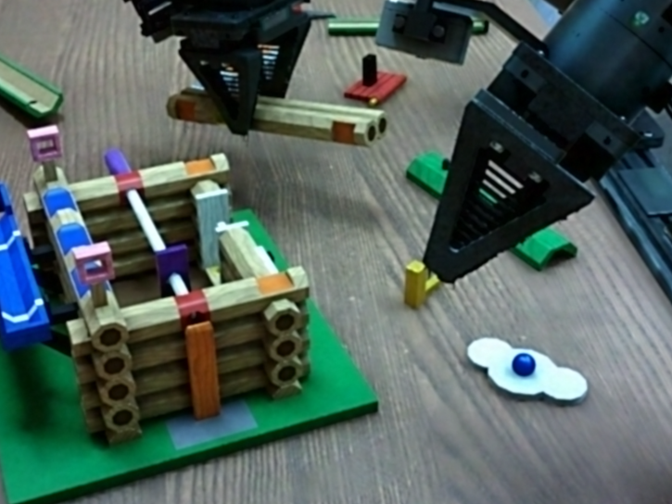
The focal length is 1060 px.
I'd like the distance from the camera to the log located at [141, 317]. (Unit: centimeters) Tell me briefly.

The depth is 61 cm.

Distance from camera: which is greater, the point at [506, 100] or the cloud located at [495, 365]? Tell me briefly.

The cloud located at [495, 365] is further away.

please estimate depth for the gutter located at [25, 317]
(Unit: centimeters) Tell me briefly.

Somewhere near 62 cm.

